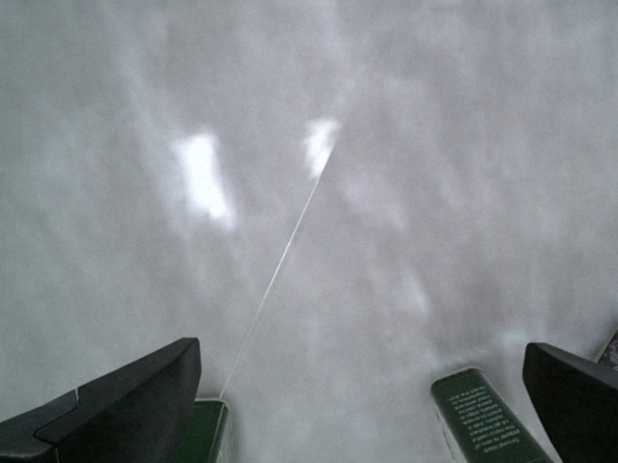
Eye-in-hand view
> Give me the depth of the surface at (x=151, y=447). (in centimeters)
It's roughly 8.0 cm from the lens.
> Give me the depth of the surface at (x=210, y=417). (in centimeters)
It's roughly 21.8 cm from the lens.
> Give me the depth of the surface at (x=69, y=425). (in centimeters)
It's roughly 6.0 cm from the lens.
> Give me the depth of the surface at (x=174, y=452). (in centimeters)
It's roughly 9.0 cm from the lens.
> Give me the depth of the surface at (x=603, y=443). (in centimeters)
It's roughly 7.7 cm from the lens.
> Give me the depth of the surface at (x=174, y=353). (in centimeters)
It's roughly 9.2 cm from the lens.
> Is it more than 7 cm from the camera to the surface at (x=521, y=449)?
Yes.
> Can you measure the surface at (x=174, y=353) to the surface at (x=210, y=417) (centimeters)?
Approximately 14.6 cm.
